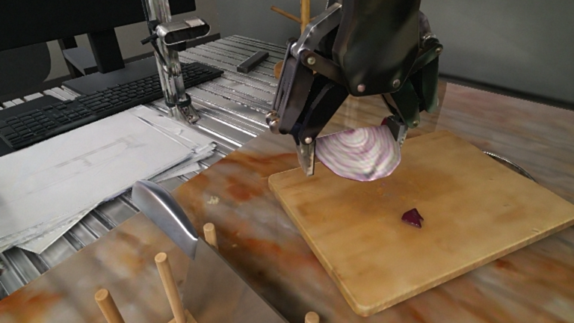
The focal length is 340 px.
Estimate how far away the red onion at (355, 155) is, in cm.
30.6
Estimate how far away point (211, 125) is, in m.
0.65
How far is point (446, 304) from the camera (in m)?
0.34
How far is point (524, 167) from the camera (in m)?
0.53
